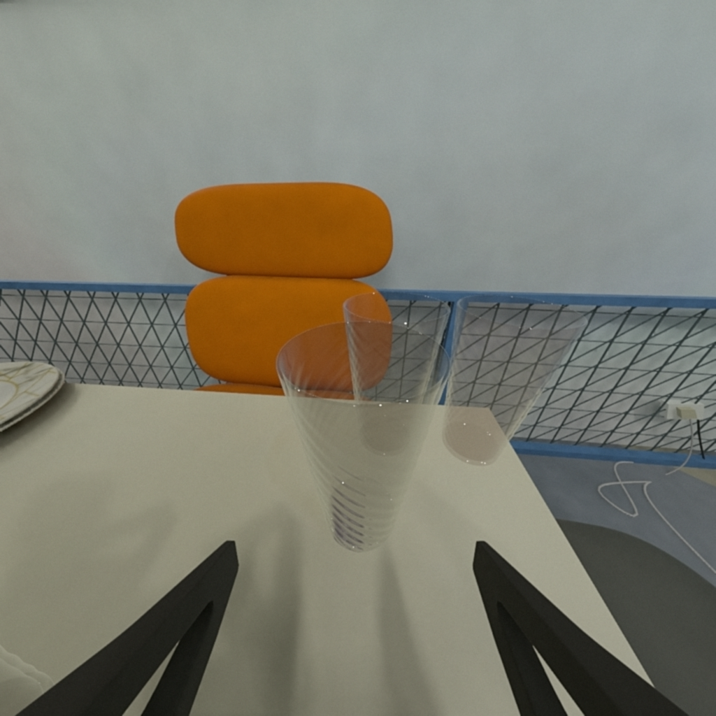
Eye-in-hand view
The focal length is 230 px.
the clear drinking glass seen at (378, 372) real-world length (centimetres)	11.2
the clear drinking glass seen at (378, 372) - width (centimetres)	6.7
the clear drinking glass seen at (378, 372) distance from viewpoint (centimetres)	16.4
